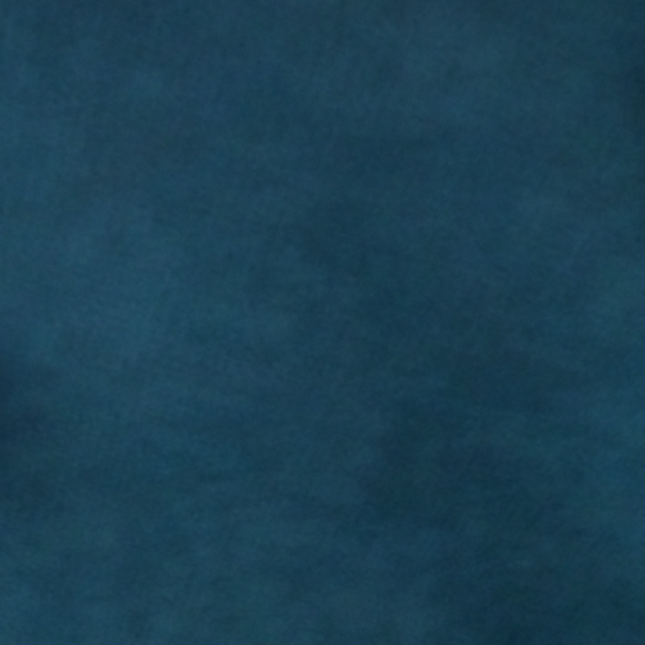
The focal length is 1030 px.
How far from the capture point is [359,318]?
0.29 metres

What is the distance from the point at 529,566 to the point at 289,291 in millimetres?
130

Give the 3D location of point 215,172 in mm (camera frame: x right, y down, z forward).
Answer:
(-27, -38, 265)

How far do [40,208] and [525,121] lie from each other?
0.13 m

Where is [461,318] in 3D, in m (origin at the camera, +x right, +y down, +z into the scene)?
(0.039, -0.001, 0.285)

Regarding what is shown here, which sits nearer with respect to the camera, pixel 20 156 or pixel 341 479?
pixel 20 156

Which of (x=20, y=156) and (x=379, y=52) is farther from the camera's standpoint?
(x=20, y=156)

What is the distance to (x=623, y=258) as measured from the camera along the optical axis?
271 mm

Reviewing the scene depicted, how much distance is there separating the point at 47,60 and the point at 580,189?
135mm

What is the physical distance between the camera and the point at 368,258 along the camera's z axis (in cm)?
27.6

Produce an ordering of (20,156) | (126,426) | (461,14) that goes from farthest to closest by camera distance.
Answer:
(126,426), (20,156), (461,14)

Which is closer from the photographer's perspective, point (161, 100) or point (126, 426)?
point (161, 100)

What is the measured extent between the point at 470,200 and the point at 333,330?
0.06 metres

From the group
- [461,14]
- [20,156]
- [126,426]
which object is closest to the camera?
[461,14]

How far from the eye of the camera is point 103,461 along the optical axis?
12.66 inches

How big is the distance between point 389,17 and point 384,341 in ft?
0.30

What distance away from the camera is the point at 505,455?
1.020ft

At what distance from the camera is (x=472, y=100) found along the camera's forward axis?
0.820 ft

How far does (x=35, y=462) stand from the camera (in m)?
0.32

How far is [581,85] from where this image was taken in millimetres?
246

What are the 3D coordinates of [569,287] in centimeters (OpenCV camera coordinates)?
(6.7, -0.9, 27.7)

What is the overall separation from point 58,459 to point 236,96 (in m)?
0.13

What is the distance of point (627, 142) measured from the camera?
0.25 metres
